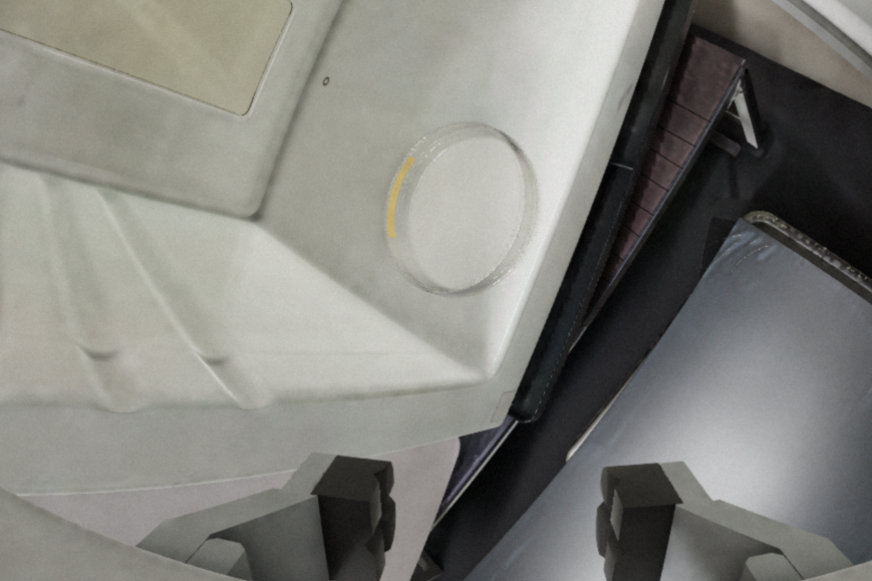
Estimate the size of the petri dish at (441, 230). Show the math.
Actual size ≈ 9.0 cm
Opposite edges: (433, 292), (488, 126)
Size in the image = √((488 - 433)² + (292 - 126)²) = 175 px
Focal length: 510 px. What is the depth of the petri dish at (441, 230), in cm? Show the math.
Depth = focal length · actual size / size in the image = 510 · 9.0 / 175 = 26.2 cm
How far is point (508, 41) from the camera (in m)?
0.289
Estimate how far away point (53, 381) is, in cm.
9.5
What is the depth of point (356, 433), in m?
0.188
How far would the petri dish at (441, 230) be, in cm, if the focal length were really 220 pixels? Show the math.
Depth = focal length · actual size / size in the image = 220 · 9.0 / 175 = 11.3 cm
